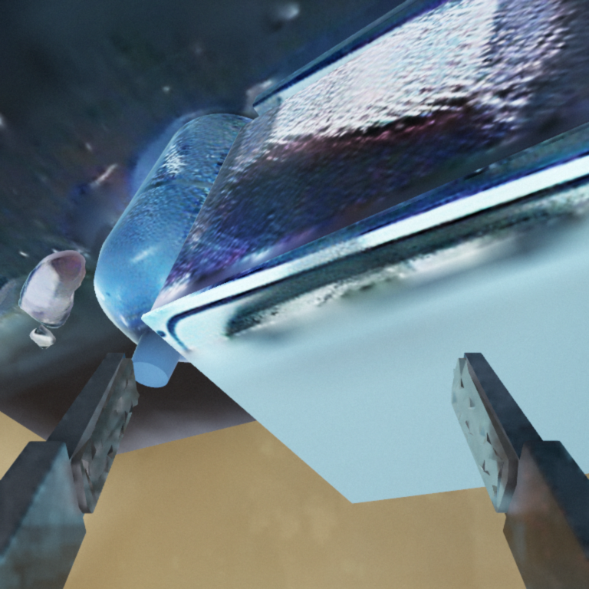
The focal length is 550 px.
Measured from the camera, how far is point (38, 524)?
0.10 meters

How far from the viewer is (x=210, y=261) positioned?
555mm

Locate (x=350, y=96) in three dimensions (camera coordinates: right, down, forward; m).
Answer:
(0.064, -0.230, 0.637)

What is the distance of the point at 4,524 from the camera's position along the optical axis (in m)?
0.09

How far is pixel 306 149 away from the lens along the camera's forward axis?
0.60m

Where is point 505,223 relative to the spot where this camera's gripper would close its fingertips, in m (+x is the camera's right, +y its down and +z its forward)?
(0.153, -0.075, 0.252)

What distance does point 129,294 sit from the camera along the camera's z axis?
73.5 centimetres

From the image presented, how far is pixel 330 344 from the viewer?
53.2 cm

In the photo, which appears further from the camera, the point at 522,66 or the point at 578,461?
the point at 578,461

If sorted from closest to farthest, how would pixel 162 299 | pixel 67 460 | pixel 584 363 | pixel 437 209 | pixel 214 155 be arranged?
pixel 67 460, pixel 437 209, pixel 584 363, pixel 162 299, pixel 214 155

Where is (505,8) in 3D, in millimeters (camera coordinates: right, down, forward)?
(208, -283, 542)

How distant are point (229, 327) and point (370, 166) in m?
0.20

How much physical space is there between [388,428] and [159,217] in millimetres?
398

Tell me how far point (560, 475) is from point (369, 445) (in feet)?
1.87

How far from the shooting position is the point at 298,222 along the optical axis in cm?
49.6

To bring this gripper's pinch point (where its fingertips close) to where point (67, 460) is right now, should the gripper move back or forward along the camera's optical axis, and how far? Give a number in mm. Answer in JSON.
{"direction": "back", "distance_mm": 39}

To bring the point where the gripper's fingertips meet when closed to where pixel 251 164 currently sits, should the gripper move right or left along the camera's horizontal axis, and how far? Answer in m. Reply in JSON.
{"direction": "left", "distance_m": 0.053}

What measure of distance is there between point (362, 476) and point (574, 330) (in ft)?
1.15

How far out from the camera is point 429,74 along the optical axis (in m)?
0.54

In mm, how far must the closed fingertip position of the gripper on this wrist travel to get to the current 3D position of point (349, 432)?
512

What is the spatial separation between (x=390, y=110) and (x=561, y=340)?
26.7 centimetres

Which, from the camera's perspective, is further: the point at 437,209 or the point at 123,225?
the point at 123,225

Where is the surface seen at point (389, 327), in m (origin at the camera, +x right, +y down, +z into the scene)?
(0.087, 0.030, 0.500)

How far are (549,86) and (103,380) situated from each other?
0.40 metres

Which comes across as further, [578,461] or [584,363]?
[578,461]

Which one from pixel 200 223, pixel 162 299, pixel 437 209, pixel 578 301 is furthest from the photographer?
pixel 200 223

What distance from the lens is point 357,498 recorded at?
754 mm
